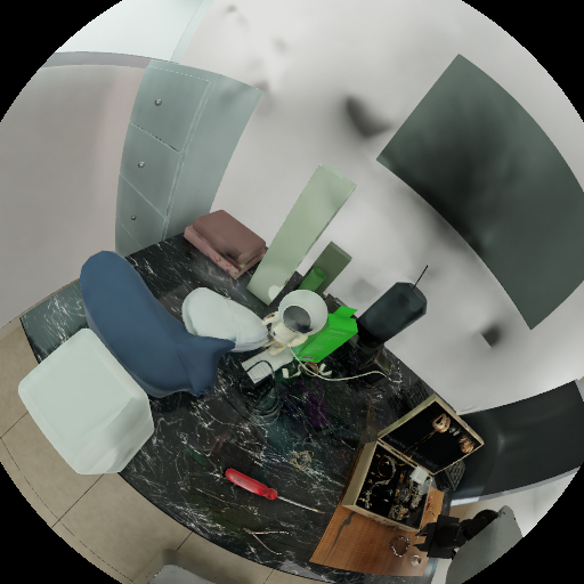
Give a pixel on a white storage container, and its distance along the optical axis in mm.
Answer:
(87, 380), 144 mm

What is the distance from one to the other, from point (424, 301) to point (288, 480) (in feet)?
1.839

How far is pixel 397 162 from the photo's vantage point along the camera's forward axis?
17.81 inches

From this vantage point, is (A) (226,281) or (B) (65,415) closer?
(B) (65,415)

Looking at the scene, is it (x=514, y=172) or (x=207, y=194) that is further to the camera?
(x=207, y=194)

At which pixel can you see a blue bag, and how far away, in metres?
(175, 359), 0.315 metres

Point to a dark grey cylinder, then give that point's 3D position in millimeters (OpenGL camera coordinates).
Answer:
[394, 310], at (285, -53, -607)

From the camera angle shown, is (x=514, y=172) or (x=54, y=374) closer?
(x=54, y=374)

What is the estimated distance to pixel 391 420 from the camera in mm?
576

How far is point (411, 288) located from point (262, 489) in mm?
594

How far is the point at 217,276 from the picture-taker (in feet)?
2.014

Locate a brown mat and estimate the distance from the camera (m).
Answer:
[348, 545], 0.272 m

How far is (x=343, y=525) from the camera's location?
310mm

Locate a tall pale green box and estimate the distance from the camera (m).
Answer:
(321, 193), 0.432 m

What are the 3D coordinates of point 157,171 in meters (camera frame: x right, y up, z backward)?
(-0.431, 0.387, -0.592)

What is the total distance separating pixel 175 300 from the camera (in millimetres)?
498

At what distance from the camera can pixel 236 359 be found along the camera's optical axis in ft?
1.595

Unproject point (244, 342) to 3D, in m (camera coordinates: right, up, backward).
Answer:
(-0.094, -0.101, -0.448)

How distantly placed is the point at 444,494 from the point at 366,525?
1.270 ft

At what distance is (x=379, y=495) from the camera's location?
368mm

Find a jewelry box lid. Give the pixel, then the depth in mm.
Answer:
(435, 451), 436 mm

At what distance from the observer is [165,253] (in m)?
0.568

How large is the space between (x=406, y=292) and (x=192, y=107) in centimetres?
77.2
